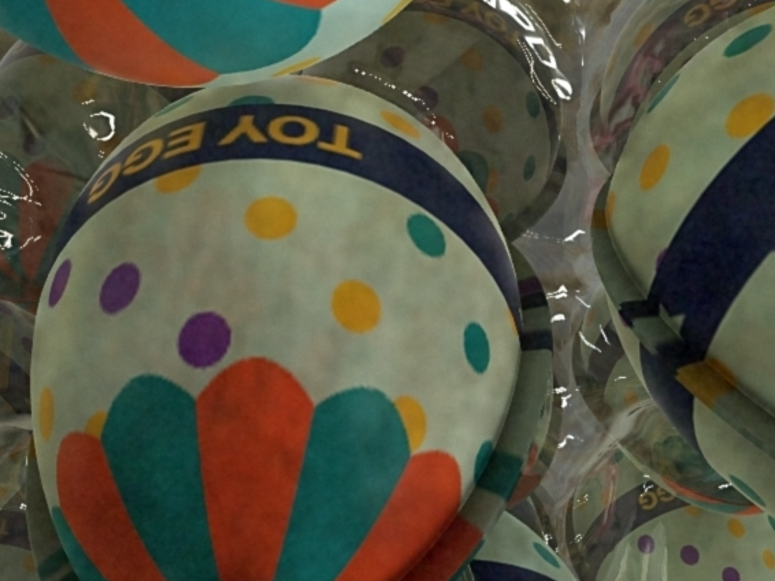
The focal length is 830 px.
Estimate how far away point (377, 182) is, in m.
0.067
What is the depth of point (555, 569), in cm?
9.9
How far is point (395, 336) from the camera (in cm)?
6.0
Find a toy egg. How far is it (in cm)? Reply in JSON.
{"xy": [359, 437], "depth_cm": 5.7}
